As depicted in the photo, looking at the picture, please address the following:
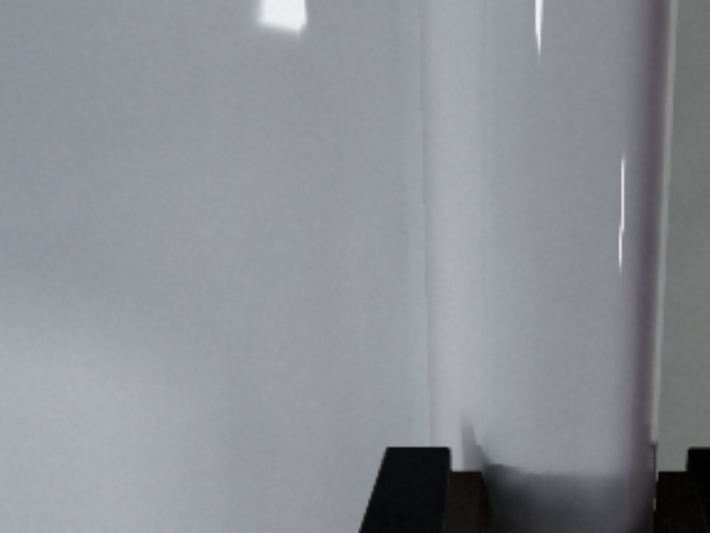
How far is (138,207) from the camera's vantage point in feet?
0.331

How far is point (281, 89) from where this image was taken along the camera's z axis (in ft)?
0.301

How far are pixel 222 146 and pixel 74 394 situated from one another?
0.094 feet

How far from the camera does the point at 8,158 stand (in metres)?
0.105

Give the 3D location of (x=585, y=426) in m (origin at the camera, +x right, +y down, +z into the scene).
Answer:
(0.013, 0.009, 0.069)

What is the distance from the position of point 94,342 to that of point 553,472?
1.96 inches

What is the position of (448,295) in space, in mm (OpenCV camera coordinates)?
(6, 2, 82)

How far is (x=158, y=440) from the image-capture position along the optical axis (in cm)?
10.9

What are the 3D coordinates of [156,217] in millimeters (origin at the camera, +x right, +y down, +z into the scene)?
(-16, -4, 101)

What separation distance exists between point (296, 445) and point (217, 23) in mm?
35

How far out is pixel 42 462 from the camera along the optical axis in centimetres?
11.5

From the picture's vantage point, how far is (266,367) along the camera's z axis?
101 mm

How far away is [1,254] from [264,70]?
3.1 centimetres

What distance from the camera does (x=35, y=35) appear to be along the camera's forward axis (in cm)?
9.9

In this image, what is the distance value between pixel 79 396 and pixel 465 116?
0.053 meters

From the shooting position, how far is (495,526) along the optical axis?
0.075m

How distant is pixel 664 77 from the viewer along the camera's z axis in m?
0.063
